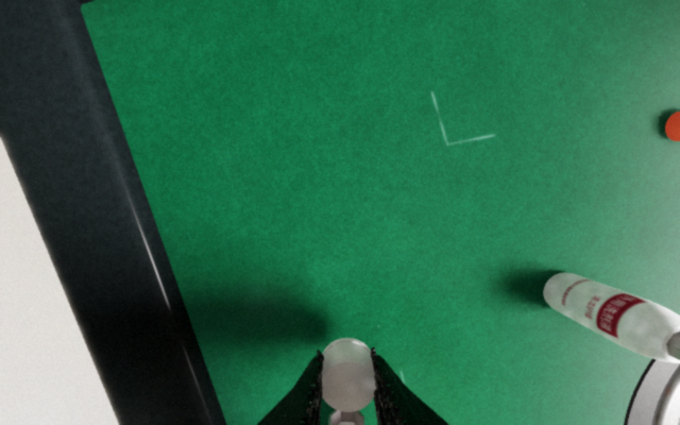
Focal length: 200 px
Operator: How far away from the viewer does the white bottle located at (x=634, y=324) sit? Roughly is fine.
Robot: I'd say 10cm.
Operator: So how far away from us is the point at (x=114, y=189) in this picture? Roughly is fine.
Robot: I'd say 12cm.
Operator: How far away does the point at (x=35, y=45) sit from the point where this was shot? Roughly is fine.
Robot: Roughly 11cm.
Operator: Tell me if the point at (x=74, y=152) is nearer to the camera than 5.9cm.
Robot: nope
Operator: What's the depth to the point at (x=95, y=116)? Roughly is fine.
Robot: 12cm.
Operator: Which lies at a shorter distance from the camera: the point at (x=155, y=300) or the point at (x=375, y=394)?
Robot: The point at (x=375, y=394) sits closer.
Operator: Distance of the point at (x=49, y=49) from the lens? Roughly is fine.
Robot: Close to 11cm.
